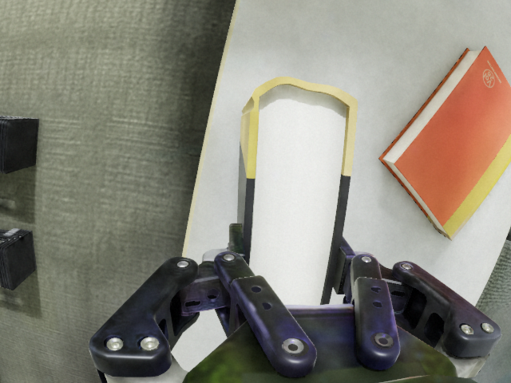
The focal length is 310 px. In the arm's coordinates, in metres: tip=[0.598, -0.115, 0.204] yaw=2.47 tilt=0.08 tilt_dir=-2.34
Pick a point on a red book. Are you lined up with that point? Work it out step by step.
Red book: at (486, 113)
Going straight down, the gripper lands at: (254, 175)
Offset right in the picture ≈ 0.318 m
Offset up in the picture ≈ 0.122 m
Picture right, in the arm's axes = (cos(yaw), sin(yaw)) = (cos(2.47), sin(2.47)) = (-0.783, 0.622)
Picture up, in the arm's axes = (-sin(yaw), cos(yaw)) = (-0.622, -0.783)
Move = offset right × picture right + offset up × picture up = 0.318 × (-0.783, 0.622) + 0.122 × (-0.622, -0.783) = (-0.325, 0.102) m
Target = tip + move = (0.598, -0.115) + (-0.325, 0.102) = (0.273, -0.013) m
Distance to move = √((-0.325)² + 0.102²) = 0.341 m
Lined up (within 0.02 m)? 0.341 ≥ 0.02, so no
